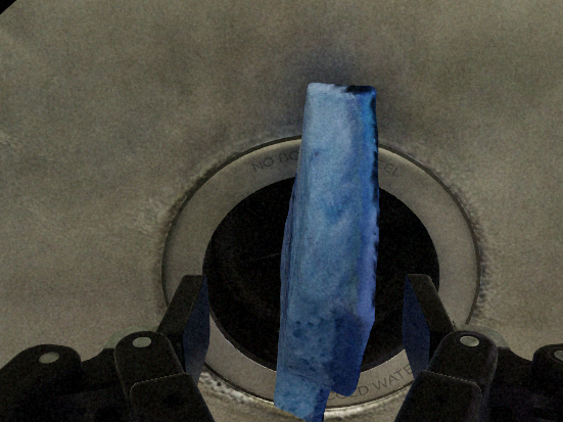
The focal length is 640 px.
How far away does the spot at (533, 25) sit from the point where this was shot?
19.1 cm
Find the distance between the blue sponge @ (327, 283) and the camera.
13.9 cm
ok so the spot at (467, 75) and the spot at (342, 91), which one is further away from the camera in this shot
The spot at (467, 75)
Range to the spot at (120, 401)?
13.7 cm
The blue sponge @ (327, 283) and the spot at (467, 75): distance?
9.7 cm
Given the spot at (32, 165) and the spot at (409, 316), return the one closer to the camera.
The spot at (409, 316)
